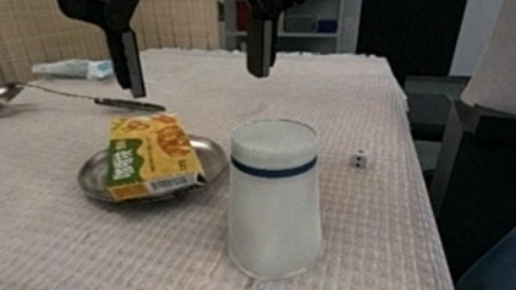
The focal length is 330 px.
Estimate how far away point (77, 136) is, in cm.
42.0
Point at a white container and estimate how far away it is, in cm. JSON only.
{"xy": [281, 178], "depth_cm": 18.5}
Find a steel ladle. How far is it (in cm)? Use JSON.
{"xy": [0, 99], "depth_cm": 52.2}
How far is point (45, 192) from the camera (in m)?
0.30
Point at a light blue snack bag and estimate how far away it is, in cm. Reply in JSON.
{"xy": [56, 72], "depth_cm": 68.3}
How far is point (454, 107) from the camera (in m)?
0.51
